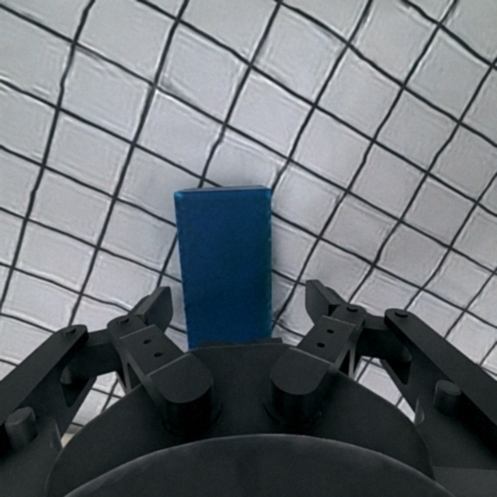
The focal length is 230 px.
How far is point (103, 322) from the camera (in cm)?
17.4
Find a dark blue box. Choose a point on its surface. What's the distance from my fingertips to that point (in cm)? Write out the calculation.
Where the fingertips would meet: at (239, 293), depth ~ 15.2 cm
Dark blue box: at (215, 231), depth ~ 12.9 cm
Ahead = object depth - fingertip depth = 12.9 - 15.2 = -2.3 cm
Right of the fingertips ~ -1.3 cm
Down from the fingertips ~ -3.9 cm
Distance = sqrt(ahead**2 + right**2 + down**2) = sqrt((-2.3)**2 + (-1.3)**2 + (-3.9)**2) = 4.7 cm
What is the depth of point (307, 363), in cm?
6.0
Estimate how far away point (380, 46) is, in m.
0.144
